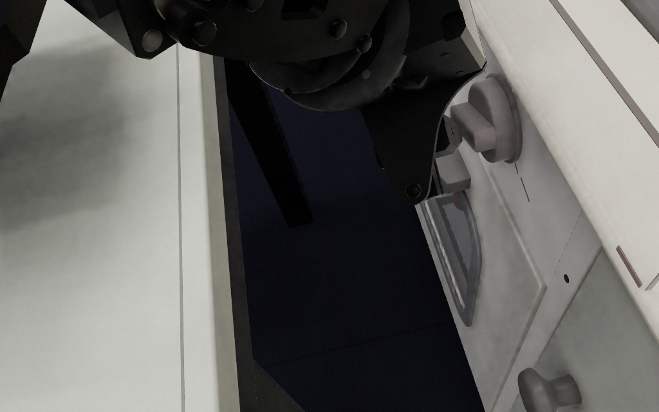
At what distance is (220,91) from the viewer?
0.269 metres

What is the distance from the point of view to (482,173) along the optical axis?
29.8 centimetres

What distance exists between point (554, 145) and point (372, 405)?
1.740ft

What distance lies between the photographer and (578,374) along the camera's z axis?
225 millimetres

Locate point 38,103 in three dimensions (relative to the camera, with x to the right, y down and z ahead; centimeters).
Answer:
(-12.2, -4.3, 21.3)

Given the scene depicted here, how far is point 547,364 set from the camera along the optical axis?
265 mm

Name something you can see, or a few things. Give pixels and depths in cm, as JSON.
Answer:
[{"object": "oven knob", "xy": [494, 138], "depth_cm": 22.9}]

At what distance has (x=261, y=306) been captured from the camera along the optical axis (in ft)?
2.404

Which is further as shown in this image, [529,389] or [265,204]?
[265,204]

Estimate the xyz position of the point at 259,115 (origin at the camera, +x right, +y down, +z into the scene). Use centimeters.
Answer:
(-8.1, -10.5, 59.2)

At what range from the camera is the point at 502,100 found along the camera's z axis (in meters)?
0.227

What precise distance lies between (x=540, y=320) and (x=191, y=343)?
195mm

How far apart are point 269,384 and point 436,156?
0.142m

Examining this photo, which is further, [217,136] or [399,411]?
[399,411]

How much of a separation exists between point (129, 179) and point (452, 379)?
55.4 cm

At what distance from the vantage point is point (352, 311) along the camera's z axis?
70.5 centimetres

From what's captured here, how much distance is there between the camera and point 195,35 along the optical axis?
0.255 ft

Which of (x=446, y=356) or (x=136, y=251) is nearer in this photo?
(x=136, y=251)
